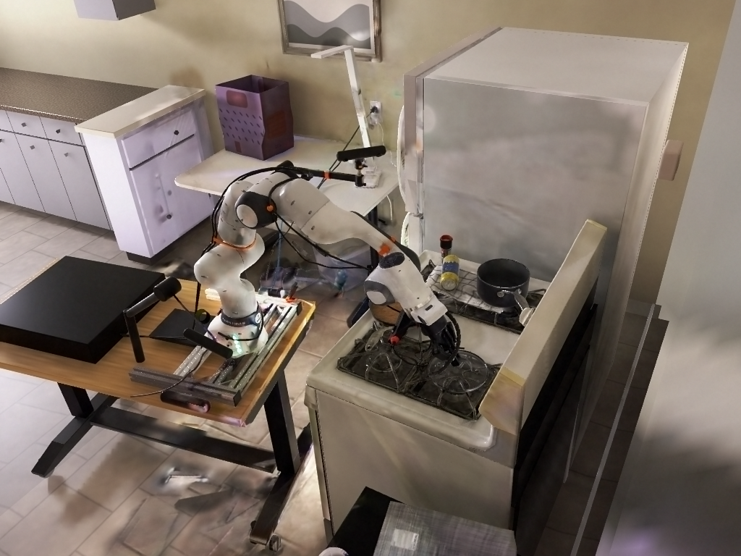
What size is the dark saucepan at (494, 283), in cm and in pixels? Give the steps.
Real size ≈ 15.8 cm
Endpoints: (476, 283), (528, 284)
Size in the image = sqrt((528 - 476)^2 + (284 - 283)^2) = 52 px
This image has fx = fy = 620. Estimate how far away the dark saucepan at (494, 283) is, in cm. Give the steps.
Distance = focal length * real size / size in the image = 620 * 15.8 / 52 = 188.4 cm
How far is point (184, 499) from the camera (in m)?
2.531
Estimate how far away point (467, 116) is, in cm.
196.4
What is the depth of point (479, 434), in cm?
157.0
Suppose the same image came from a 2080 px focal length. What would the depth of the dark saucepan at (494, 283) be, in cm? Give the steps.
Distance = focal length * real size / size in the image = 2080 * 15.8 / 52 = 632.0 cm
